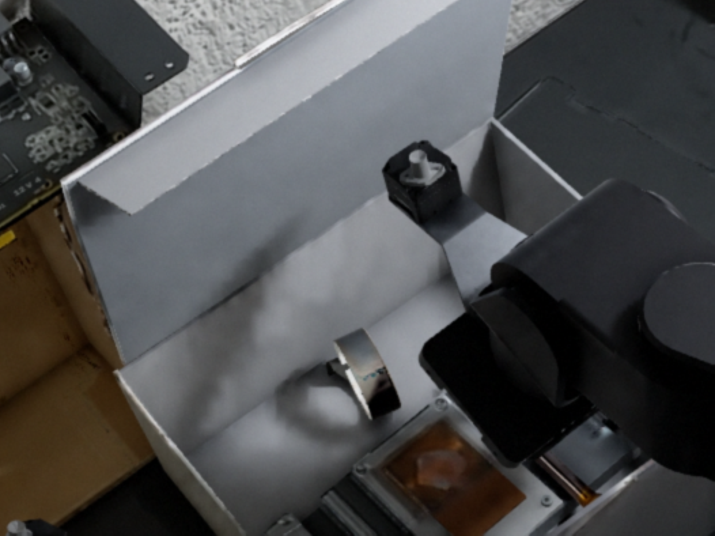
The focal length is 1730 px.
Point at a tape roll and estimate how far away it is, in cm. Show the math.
Pixel: (362, 369)
Opposite edges: (340, 337), (380, 417)
Apparent span = sqrt((380 - 340)^2 + (417 - 337)^2) = 89 px
Real span ≈ 4.5 cm
Distance = focal length * real span / apparent span = 1730 * 4.5 / 89 = 87.5 cm
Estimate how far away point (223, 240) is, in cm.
79.2
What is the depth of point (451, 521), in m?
0.84
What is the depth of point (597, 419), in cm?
85.6
